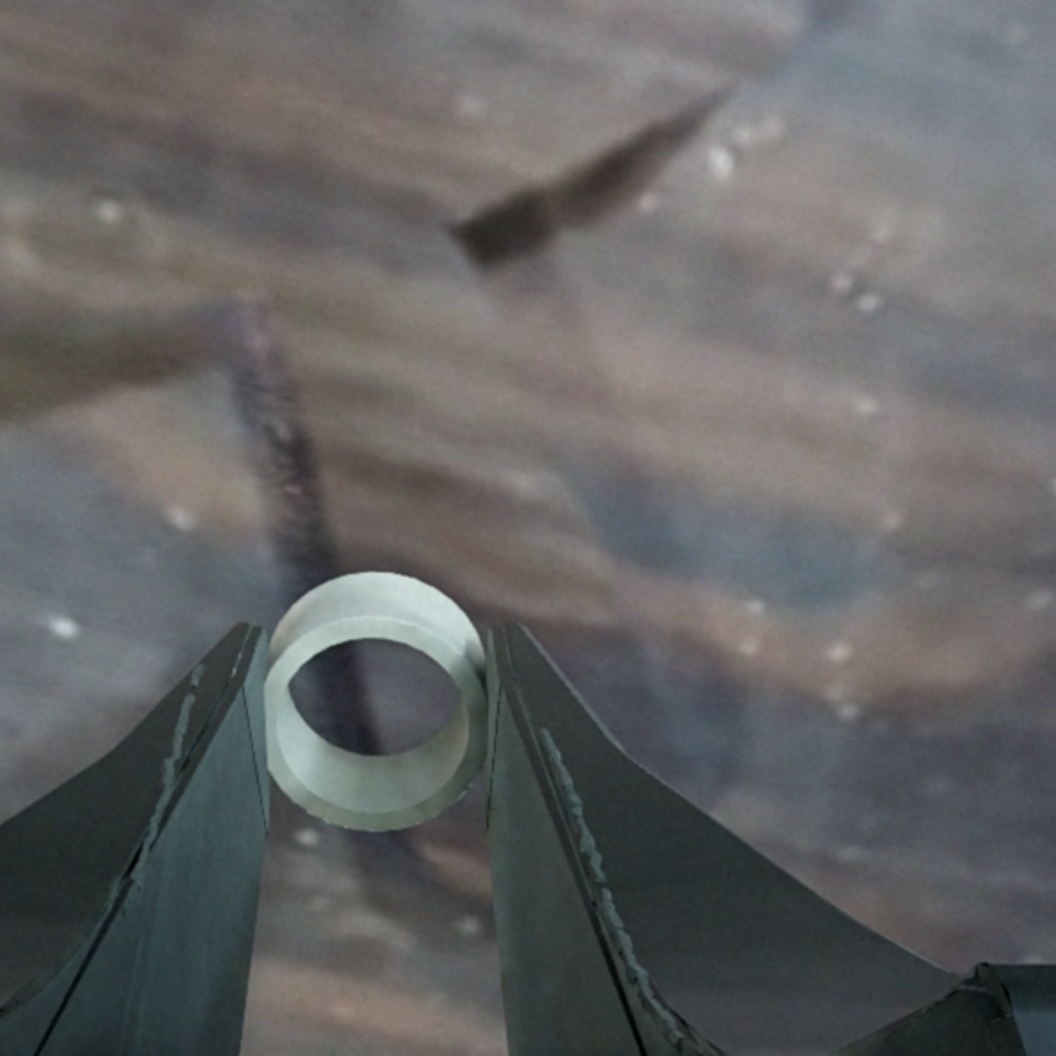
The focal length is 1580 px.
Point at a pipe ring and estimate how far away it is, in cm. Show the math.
Pixel: (394, 778)
Edges: (376, 573), (376, 831)
Size in the image = 831 - 573 = 258 px
True size: about 2.3 cm
Distance = focal length * true size / size in the image = 1580 * 2.3 / 258 = 14.1 cm
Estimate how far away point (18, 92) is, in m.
0.16
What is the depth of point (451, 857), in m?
0.19
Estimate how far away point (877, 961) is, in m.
0.07
